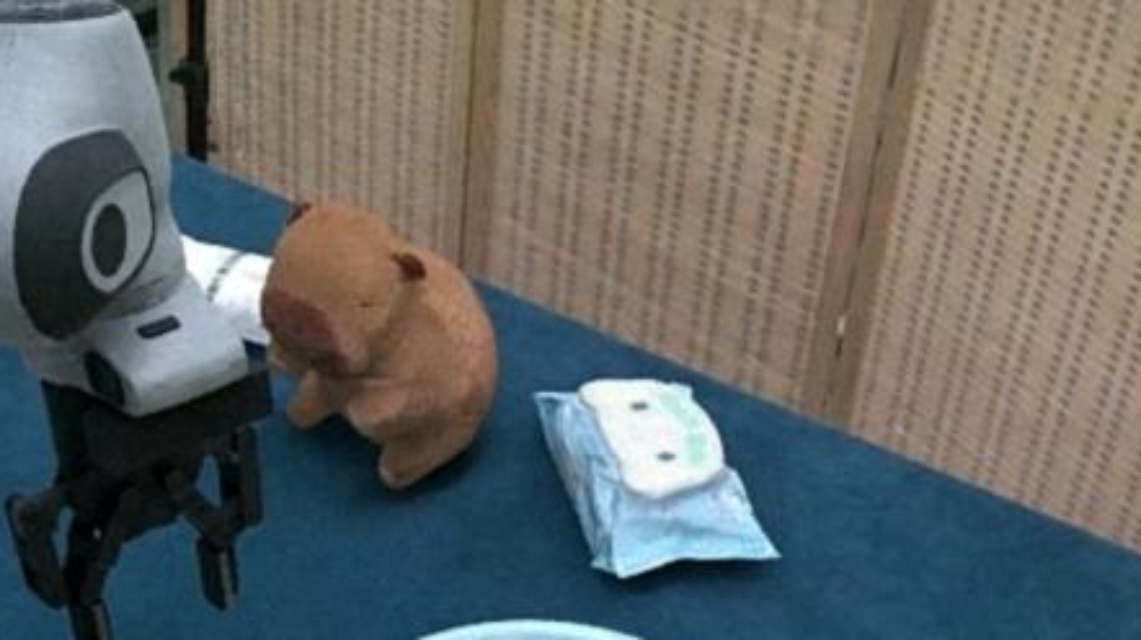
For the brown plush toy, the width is 0.18 m.
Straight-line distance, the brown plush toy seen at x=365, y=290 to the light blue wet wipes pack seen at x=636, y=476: 0.21 m.
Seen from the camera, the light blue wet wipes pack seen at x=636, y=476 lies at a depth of 1.50 m.
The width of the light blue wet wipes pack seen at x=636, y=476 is 0.10 m.
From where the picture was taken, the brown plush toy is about 1.46 m away.
